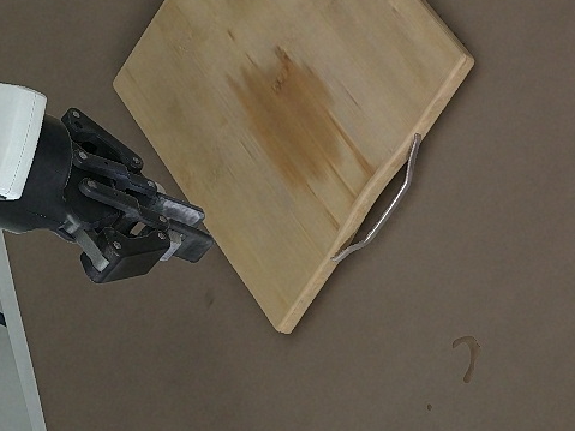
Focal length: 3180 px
camera depth of pixel (442, 130): 2.17 meters
the wooden cutting board near (336, 76) camera range: 2.25 meters
pixel (270, 363) distance from viewpoint: 2.24 meters
pixel (455, 274) distance to camera: 2.12 meters
pixel (257, 70) camera depth: 2.32 meters
Euclidean the wooden cutting board near (336, 76)–pixel (431, 55): 0.10 meters
